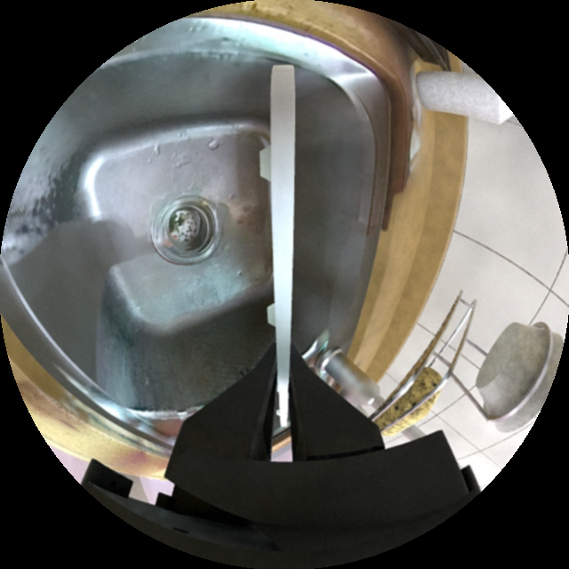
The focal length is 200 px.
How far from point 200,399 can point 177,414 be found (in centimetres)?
4.2

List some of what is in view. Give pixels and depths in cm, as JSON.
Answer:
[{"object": "drain strainer", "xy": [184, 235], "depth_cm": 30.7}, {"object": "wire sink caddy", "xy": [424, 399], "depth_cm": 9.8}, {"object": "white sink grid", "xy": [284, 159], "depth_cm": 3.9}, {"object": "round dish", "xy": [480, 388], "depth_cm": 6.3}]

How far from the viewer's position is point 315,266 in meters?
0.32

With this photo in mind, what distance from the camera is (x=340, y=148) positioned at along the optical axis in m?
0.19

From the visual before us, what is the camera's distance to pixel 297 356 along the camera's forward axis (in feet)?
0.28

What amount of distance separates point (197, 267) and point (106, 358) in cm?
20.4

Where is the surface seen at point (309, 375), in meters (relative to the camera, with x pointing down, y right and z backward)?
(0.034, 0.009, -0.068)

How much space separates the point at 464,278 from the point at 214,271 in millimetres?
427

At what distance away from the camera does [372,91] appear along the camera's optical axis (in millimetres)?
114

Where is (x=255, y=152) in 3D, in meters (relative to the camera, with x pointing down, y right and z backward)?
(-0.207, -0.045, -0.259)

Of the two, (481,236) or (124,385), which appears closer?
(124,385)

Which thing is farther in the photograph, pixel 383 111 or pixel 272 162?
pixel 383 111

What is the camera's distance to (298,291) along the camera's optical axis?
0.37 meters

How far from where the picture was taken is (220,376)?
26.1 cm

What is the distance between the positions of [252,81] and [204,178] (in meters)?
0.17

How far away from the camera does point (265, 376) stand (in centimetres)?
6.7

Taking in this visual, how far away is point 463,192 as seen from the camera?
0.18m

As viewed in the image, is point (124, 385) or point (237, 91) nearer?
point (237, 91)
